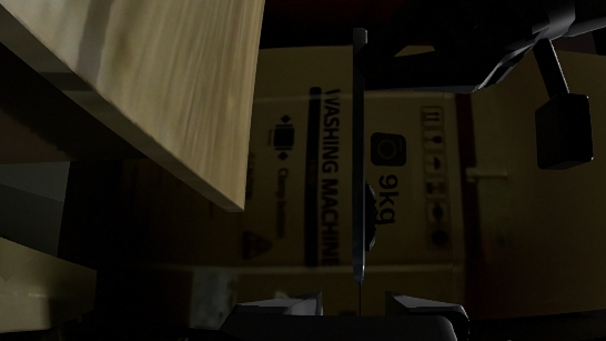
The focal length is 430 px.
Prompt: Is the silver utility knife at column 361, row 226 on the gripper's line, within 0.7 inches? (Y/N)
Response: N

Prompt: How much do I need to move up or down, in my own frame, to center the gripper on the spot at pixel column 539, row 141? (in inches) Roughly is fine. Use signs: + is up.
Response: 3

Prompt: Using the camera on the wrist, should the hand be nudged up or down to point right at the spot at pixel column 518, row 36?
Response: up

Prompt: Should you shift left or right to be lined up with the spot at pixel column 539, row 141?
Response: right

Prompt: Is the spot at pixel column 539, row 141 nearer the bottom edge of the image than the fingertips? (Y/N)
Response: N

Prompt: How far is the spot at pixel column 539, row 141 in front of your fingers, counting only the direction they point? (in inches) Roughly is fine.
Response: 3

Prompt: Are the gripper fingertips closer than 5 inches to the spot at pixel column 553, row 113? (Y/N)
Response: N

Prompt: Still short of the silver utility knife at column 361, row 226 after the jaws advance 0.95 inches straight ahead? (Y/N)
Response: Y

